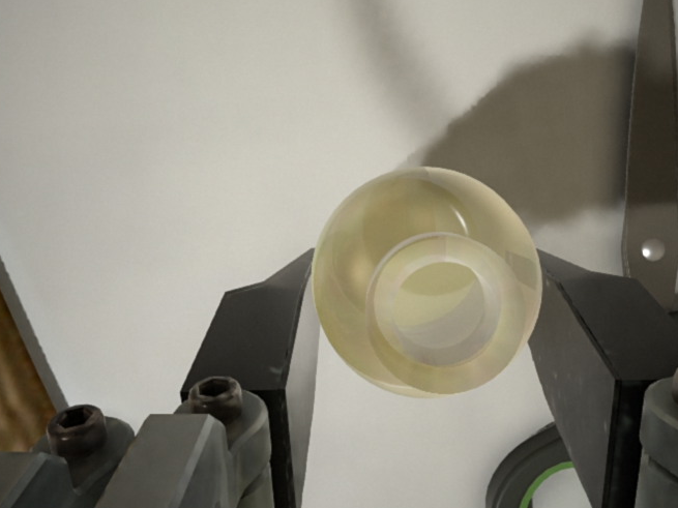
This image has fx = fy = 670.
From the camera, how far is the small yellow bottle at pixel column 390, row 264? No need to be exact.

8 centimeters.

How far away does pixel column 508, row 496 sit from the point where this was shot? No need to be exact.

17 centimeters.

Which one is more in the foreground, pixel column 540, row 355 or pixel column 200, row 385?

Pixel column 200, row 385.

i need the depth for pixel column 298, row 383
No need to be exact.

9 centimeters.

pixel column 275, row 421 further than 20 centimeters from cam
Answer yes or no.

No.

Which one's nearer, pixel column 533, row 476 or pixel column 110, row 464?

Pixel column 110, row 464.

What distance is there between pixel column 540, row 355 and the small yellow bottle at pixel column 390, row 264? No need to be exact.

4 centimeters.

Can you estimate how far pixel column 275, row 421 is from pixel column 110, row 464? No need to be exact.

2 centimeters.

